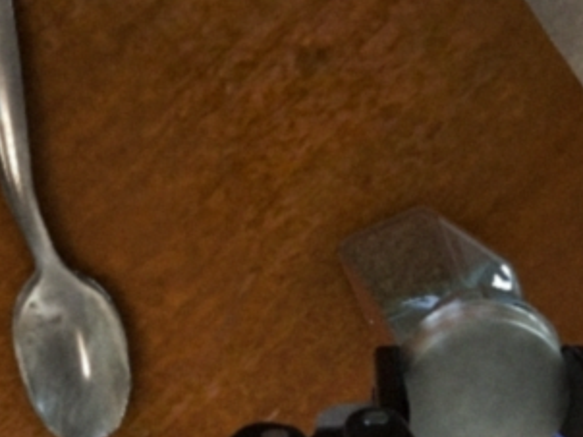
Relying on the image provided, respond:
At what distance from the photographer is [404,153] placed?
10.30 inches

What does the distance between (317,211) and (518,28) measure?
0.106m

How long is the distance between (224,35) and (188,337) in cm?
11.6

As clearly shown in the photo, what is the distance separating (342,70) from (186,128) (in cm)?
6.2

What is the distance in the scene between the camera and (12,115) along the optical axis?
234 mm

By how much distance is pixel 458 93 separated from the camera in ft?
0.849

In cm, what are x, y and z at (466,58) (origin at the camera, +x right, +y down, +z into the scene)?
(6.9, -6.1, 25.7)

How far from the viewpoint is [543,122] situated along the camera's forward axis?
10.40 inches

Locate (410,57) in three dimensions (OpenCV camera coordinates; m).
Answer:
(0.046, -0.060, 0.255)

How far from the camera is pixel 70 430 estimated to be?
252 millimetres

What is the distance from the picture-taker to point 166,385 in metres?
0.272

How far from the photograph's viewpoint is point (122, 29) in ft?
0.803

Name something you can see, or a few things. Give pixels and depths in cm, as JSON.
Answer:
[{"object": "silver spoon", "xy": [85, 408], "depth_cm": 25.7}]

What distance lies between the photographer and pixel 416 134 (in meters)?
0.261
